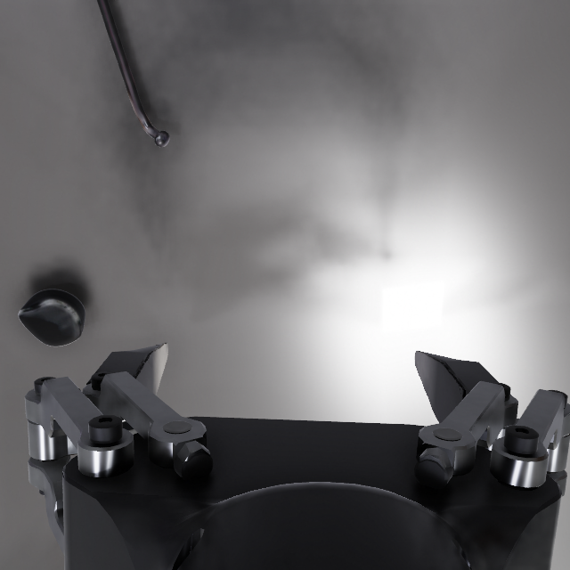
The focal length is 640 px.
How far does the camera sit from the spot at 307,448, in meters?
Its depth is about 0.130 meters.
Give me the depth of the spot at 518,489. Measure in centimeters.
The depth is 12.2 centimeters.
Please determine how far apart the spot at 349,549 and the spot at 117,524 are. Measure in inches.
1.8 inches or so.
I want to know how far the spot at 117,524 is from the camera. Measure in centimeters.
10.6 centimeters.
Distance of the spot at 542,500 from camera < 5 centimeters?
Nope.
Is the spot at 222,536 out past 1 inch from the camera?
Yep.
